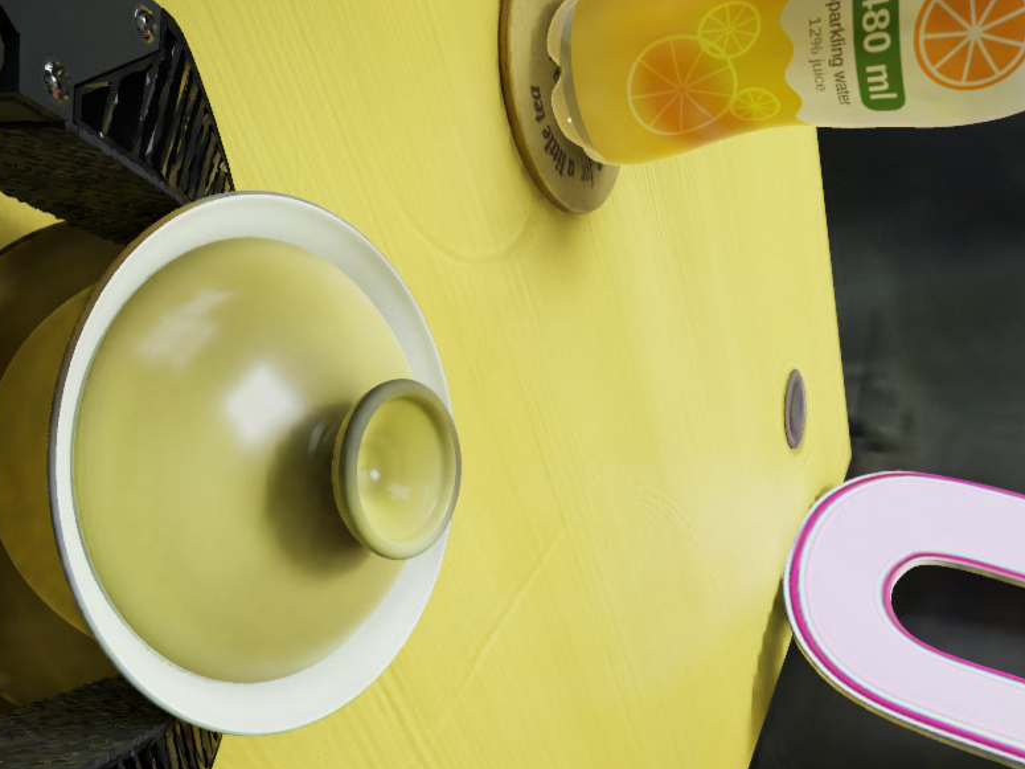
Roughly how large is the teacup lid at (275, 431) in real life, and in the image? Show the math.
Physical size ≈ 6.8 cm
Endpoints: (109, 598), (386, 321)
Size in pixels = √((386 - 109)² + (598 - 321)²) = 392 px
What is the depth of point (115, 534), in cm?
13.7
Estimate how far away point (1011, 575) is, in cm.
67.7
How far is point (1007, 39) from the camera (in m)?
0.266
